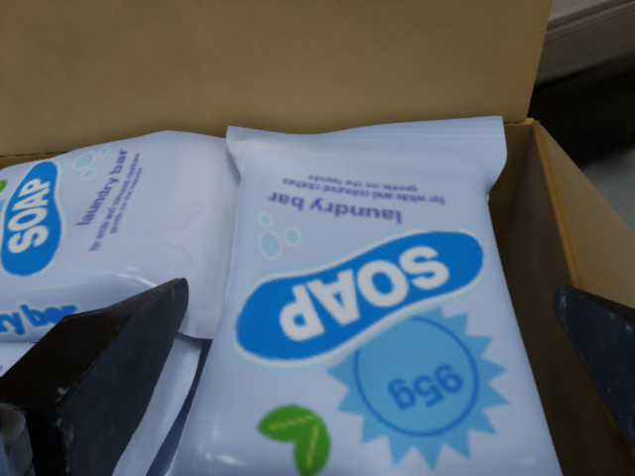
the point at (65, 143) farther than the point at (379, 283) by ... 69 mm
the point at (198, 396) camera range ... 95 mm
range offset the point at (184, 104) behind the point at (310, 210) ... 42 mm
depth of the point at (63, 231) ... 152 mm
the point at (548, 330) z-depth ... 155 mm
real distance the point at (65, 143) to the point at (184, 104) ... 48 mm
